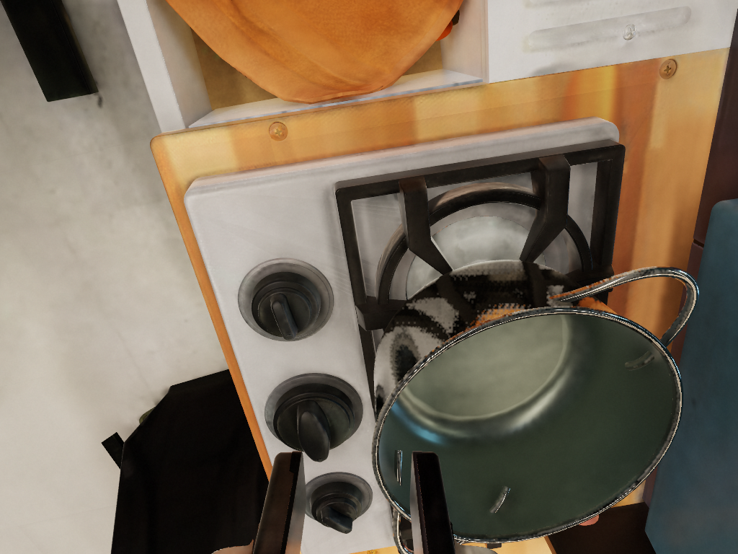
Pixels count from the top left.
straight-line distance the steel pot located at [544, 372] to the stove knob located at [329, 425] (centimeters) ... 12.7
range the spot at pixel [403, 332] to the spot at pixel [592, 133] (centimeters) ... 13.3
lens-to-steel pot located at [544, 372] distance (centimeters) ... 25.9
